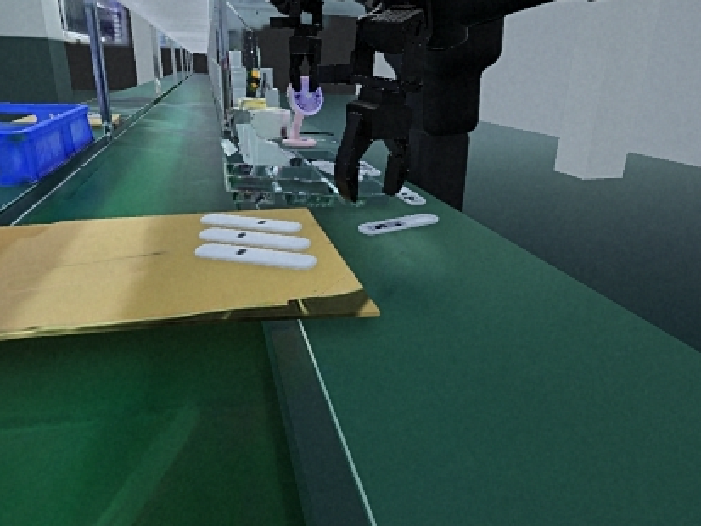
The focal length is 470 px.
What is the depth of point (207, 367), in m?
0.43
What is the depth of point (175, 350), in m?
0.46
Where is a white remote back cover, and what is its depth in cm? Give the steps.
Pixel: (258, 236)
Edges: (200, 233), (310, 245)
Span in pixels = sqrt((310 - 200)^2 + (245 - 233)^2) = 111 px
Actual span ≈ 15.4 cm
Distance from the camera = focal length * actual span / span in pixels = 470 * 15.4 / 111 = 65.2 cm
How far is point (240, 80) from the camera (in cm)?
237.7
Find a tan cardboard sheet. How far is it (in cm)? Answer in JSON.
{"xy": [157, 282], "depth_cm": 50.0}
